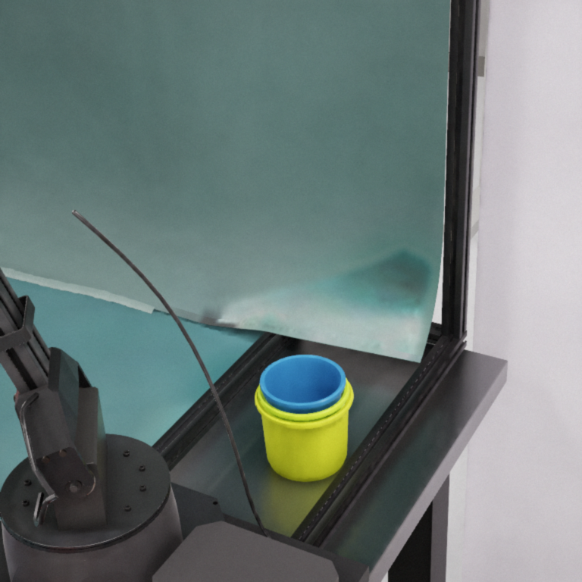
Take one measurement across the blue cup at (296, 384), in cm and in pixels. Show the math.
True size: about 7.2 cm
Edge pixels: (260, 384), (345, 384)
Size in pixels = 345 - 260 = 85 px
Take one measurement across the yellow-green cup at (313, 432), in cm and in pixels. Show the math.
True size: about 7.2 cm
Edge pixels: (264, 435), (347, 430)
Size in pixels = sqrt((347 - 264)^2 + (435 - 430)^2) = 83 px
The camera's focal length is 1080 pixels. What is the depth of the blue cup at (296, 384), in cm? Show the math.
Depth = focal length * true size / size in pixels = 1080 * 7.2 / 85 = 91.5 cm
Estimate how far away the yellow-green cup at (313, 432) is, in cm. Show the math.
Depth = focal length * true size / size in pixels = 1080 * 7.2 / 83 = 93.7 cm
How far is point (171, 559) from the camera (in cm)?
76.1
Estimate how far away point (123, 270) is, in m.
1.206
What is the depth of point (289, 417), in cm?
89.4
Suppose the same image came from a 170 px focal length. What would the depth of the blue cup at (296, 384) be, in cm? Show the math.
Depth = focal length * true size / size in pixels = 170 * 7.2 / 85 = 14.4 cm
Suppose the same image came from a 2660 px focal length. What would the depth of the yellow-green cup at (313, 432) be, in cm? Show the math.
Depth = focal length * true size / size in pixels = 2660 * 7.2 / 83 = 230.7 cm
